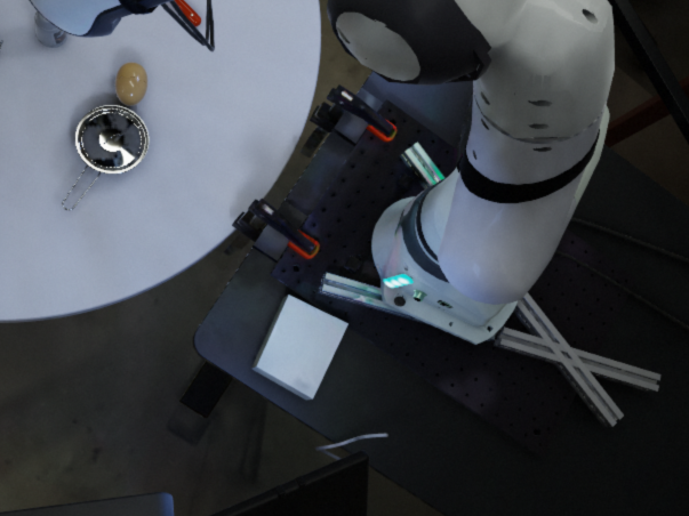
the surface at (65, 119) to the surface at (449, 370) dist	0.65 meters.
the lid at (115, 127) camera range	1.30 meters.
farthest of the surface at (346, 247) and the surface at (456, 195)	The surface at (346, 247).
